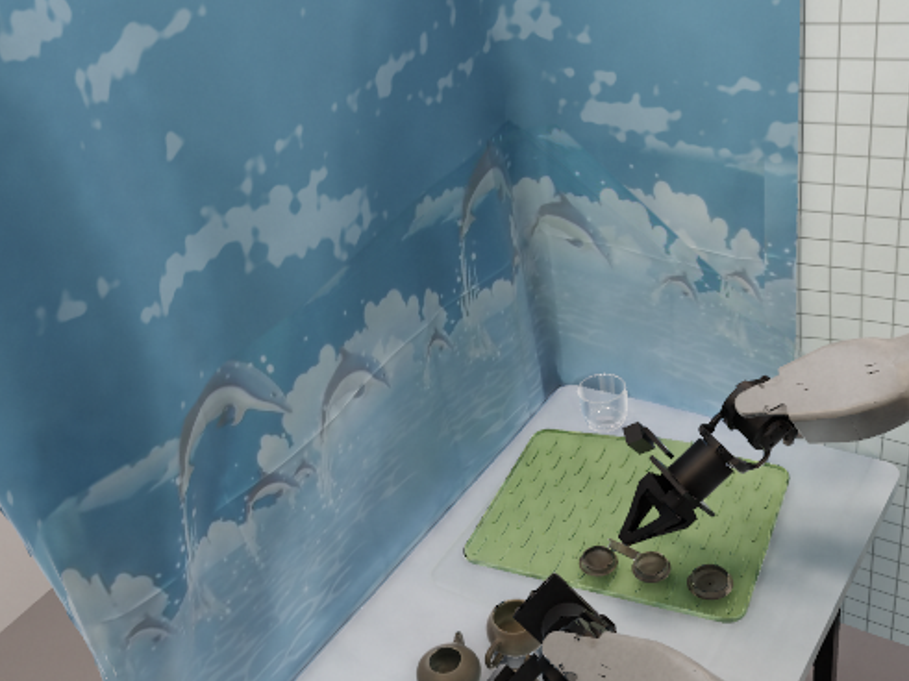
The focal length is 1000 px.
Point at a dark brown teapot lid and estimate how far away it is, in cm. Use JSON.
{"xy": [719, 587], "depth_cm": 128.3}
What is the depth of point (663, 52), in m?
1.27
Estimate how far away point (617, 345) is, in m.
1.63
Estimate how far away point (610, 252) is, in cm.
152.7
